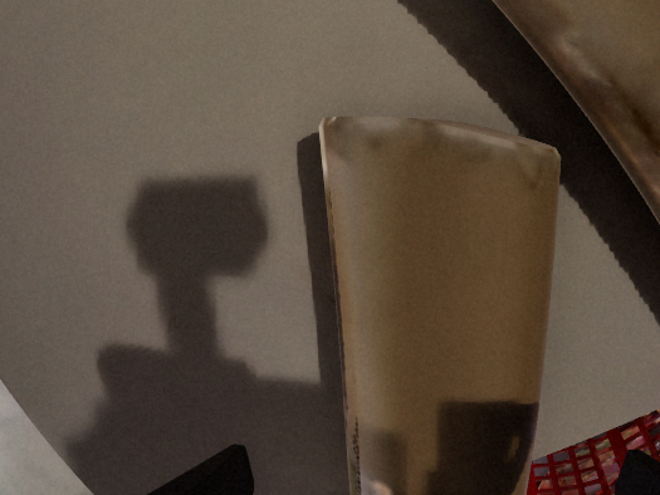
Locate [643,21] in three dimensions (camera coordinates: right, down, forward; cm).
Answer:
(6.2, -5.0, 8.2)

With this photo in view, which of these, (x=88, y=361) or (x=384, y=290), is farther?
(x=88, y=361)

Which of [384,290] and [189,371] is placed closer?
[384,290]

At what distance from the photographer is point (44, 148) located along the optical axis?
0.593 ft

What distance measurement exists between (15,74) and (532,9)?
0.194m

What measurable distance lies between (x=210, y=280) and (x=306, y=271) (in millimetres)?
38

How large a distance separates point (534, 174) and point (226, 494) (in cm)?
9.8

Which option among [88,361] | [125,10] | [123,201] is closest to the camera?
[125,10]

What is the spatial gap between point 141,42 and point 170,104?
26 millimetres

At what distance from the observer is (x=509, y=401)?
0.121 metres

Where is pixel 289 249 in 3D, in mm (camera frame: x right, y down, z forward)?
(-14, 1, 170)

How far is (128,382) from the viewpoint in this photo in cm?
20.8

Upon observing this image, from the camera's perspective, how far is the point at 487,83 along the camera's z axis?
13.9 cm

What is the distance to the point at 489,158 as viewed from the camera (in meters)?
0.101

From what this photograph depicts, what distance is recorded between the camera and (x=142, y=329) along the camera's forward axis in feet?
0.642

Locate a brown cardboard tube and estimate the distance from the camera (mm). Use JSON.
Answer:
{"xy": [419, 285], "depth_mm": 115}

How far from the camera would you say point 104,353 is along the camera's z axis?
0.674ft

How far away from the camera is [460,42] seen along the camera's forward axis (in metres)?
0.137
